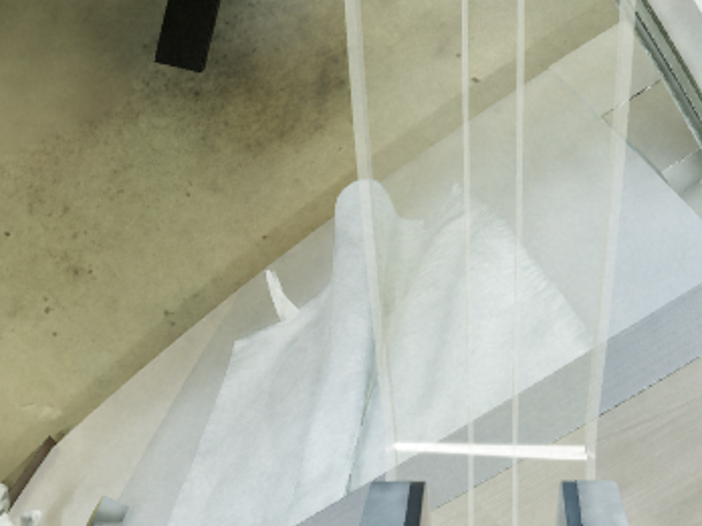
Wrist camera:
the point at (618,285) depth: 332 millimeters
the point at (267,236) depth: 1206 millimeters
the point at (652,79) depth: 578 millimeters
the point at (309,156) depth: 1147 millimeters
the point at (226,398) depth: 602 millimeters
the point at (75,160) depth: 1199 millimeters
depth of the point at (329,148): 1139 millimeters
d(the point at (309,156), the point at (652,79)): 651 millimeters
